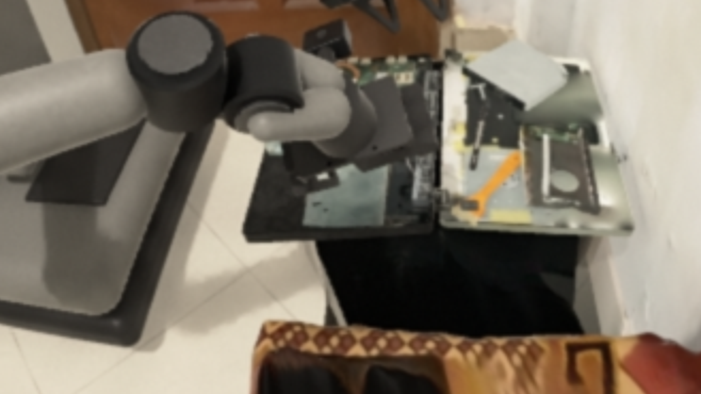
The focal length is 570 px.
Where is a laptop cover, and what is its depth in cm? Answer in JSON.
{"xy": [565, 109], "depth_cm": 79.1}
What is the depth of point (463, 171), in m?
0.71
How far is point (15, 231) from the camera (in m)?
0.68
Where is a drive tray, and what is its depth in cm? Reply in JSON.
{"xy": [548, 156], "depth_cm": 69.4}
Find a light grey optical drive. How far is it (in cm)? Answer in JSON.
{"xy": [523, 86], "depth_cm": 80.9}
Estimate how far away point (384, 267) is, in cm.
66.3
